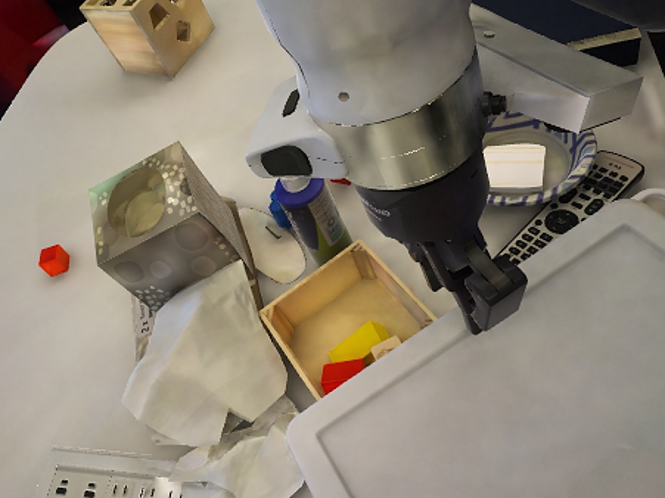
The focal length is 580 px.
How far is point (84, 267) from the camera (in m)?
0.82
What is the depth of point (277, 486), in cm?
53.5
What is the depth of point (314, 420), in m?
0.45
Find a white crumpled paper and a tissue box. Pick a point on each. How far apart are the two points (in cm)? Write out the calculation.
White crumpled paper: pixel (245, 377), depth ≈ 56.5 cm
Tissue box: pixel (151, 227), depth ≈ 55.0 cm
Gap across the image ≈ 17.1 cm
Depth gap = 56.5 - 55.0 = 1.5 cm
Straight-line distance = sqrt(gap across the image^2 + depth gap^2) = sqrt(17.1^2 + 1.5^2) = 17.2 cm
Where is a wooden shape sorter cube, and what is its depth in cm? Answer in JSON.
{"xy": [170, 30], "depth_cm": 99.2}
